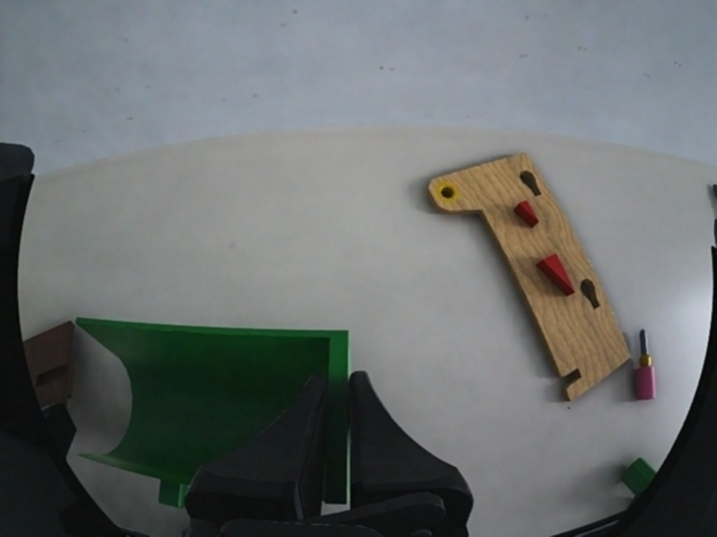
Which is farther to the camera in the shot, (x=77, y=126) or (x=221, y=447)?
(x=77, y=126)

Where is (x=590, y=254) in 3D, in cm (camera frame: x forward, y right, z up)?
(24.2, 18.6, 1.2)

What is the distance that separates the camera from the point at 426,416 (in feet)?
0.672

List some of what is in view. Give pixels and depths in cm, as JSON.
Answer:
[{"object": "pin", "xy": [646, 381], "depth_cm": 19.5}, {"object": "tan wall", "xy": [503, 202], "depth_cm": 24.6}]

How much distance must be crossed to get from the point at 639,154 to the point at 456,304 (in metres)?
0.281

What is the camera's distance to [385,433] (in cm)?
8.2

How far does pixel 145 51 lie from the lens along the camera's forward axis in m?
0.174

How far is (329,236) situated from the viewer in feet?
0.795

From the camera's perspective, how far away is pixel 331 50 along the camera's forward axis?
0.658 ft

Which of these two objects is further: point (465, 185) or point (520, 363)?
point (465, 185)

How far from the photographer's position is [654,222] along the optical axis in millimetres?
255

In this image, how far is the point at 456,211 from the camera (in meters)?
0.244

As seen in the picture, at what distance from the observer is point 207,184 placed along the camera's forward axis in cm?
25.6

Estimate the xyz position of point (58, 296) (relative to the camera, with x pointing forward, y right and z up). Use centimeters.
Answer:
(22.3, -25.3, -2.4)

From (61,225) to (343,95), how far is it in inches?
10.91

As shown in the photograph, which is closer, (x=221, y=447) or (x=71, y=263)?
(x=221, y=447)

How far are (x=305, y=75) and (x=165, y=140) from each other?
0.141 meters

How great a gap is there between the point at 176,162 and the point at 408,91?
0.644ft
